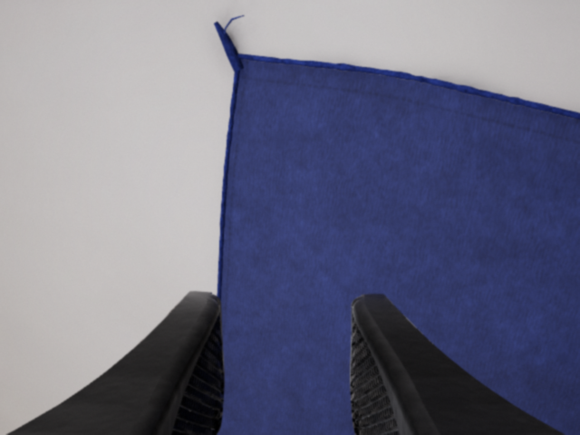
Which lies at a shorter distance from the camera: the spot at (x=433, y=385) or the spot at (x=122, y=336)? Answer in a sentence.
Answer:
It looks like the spot at (x=433, y=385) is nearer.
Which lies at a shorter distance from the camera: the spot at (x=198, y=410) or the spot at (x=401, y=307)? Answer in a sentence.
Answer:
It looks like the spot at (x=198, y=410) is nearer.
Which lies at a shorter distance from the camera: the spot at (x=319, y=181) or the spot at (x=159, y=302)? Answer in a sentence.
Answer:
It looks like the spot at (x=319, y=181) is nearer.
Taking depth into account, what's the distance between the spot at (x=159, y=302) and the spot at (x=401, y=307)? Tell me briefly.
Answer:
About 0.134 m, straight-line.
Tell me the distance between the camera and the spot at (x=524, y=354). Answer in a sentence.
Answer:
Its depth is about 0.231 m.
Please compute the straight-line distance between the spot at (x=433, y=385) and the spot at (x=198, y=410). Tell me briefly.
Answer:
Around 0.038 m.
